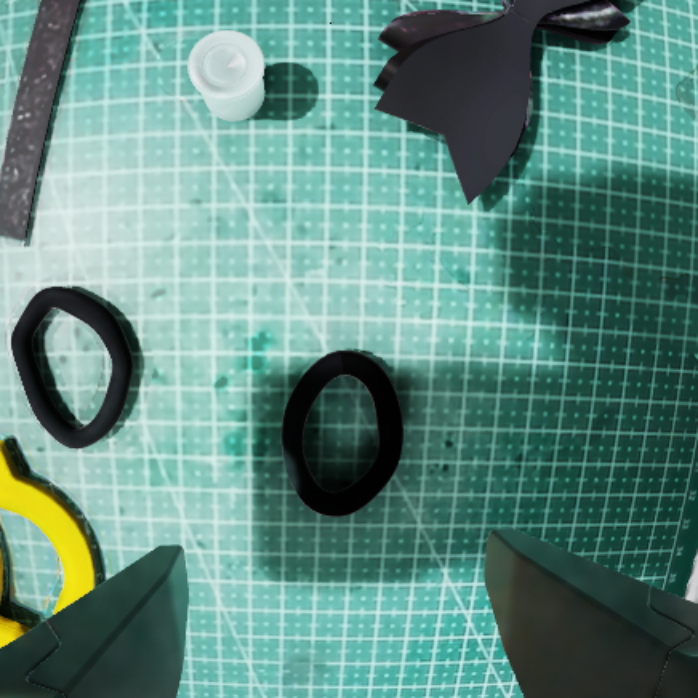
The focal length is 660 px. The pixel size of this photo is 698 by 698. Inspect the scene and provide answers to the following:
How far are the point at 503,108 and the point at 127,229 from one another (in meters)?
0.102

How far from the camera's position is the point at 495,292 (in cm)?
18.2

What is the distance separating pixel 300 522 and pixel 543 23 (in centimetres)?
15.5

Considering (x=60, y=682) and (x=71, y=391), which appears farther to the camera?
(x=71, y=391)

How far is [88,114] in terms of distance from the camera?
166mm

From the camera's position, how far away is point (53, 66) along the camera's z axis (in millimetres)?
160

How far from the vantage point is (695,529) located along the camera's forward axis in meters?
0.200

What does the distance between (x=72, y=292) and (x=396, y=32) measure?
0.358 ft

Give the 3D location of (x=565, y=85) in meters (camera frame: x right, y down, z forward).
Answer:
(0.063, -0.076, 0.174)

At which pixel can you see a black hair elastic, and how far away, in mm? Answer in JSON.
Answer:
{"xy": [393, 417], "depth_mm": 177}

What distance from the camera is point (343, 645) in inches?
7.76

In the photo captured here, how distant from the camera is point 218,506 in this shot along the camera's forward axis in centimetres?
18.6

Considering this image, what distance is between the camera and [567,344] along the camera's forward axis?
0.611 ft

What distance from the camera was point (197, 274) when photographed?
6.91 inches

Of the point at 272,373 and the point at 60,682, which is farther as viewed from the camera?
the point at 272,373

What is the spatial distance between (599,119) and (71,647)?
18.3cm

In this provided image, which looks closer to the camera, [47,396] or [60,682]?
[60,682]

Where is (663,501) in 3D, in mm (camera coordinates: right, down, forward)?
(104, 47, 197)
